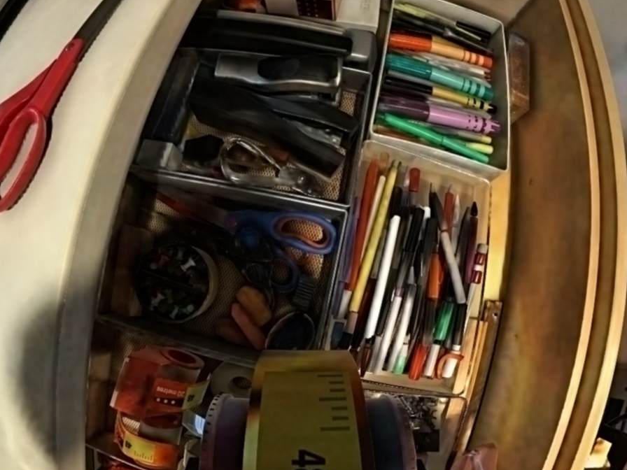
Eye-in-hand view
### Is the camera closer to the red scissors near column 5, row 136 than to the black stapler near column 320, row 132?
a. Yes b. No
a

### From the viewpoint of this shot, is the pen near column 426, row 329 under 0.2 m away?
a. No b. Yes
a

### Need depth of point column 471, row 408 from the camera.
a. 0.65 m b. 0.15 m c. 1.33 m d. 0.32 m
d

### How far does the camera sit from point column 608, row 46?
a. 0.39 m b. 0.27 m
a

